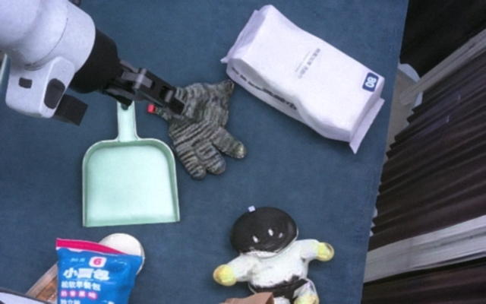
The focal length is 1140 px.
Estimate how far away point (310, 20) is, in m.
1.780
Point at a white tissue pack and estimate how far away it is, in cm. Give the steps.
Position in the image: (336, 105)
Edge pixels: (239, 34), (372, 121)
Size in the image = sqrt((372 - 239)^2 + (121 - 34)^2) = 159 px
Real size: about 23.9 cm
Distance from the camera = focal length * real size / size in the image = 1140 * 23.9 / 159 = 171.4 cm
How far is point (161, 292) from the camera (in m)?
1.666
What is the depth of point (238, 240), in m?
1.643
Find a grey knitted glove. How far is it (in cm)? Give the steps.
Position in the image: (187, 133)
Edge pixels: (183, 87), (230, 155)
Size in the image = sqrt((230 - 183)^2 + (155 - 87)^2) = 83 px
Real size: about 12.5 cm
Distance from the camera = focal length * real size / size in the image = 1140 * 12.5 / 83 = 171.7 cm
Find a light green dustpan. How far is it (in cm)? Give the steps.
Position in the image: (124, 183)
Edge pixels: (124, 110), (131, 224)
Size in the image = sqrt((131 - 124)^2 + (224 - 110)^2) = 114 px
Real size: about 16.7 cm
Distance from the camera = focal length * real size / size in the image = 1140 * 16.7 / 114 = 167.0 cm
